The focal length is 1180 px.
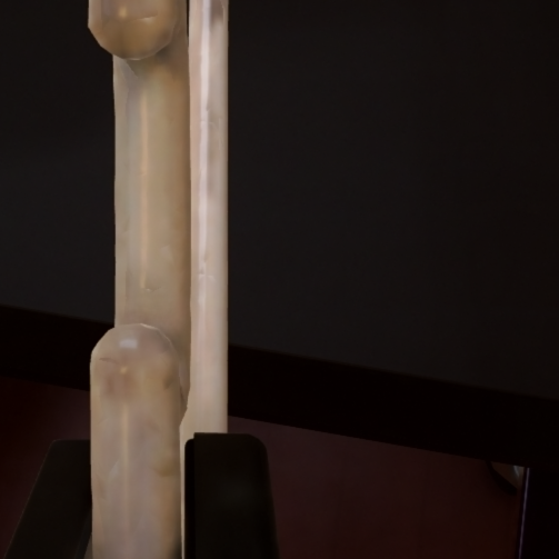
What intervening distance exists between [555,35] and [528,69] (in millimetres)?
20

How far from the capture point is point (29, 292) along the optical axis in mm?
392

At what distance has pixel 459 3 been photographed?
45.1 cm

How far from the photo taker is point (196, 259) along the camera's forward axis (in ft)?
0.58

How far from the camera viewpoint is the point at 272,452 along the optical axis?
2.773ft

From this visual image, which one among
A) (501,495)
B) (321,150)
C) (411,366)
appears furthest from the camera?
(501,495)

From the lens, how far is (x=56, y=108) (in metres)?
0.43

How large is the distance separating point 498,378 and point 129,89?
285 millimetres

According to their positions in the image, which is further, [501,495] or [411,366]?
[501,495]

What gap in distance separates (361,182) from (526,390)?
9.2cm

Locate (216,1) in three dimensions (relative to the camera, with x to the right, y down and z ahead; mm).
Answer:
(-11, -48, 201)

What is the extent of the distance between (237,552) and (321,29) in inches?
14.88

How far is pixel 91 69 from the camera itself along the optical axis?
441 mm

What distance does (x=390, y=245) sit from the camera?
1.305 ft

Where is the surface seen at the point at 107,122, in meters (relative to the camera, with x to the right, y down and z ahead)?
(-0.063, -0.057, 0.428)

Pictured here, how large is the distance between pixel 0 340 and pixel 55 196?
0.05m

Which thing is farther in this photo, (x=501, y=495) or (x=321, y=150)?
(x=501, y=495)

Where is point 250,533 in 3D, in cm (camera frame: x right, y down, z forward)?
(-0.2, 1.9, 9.0)

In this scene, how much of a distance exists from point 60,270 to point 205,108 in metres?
0.22

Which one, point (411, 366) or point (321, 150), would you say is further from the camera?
point (321, 150)

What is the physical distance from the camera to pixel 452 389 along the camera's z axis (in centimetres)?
37.5

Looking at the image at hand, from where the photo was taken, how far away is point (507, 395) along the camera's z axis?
0.37 m

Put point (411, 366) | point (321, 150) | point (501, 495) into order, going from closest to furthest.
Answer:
1. point (411, 366)
2. point (321, 150)
3. point (501, 495)
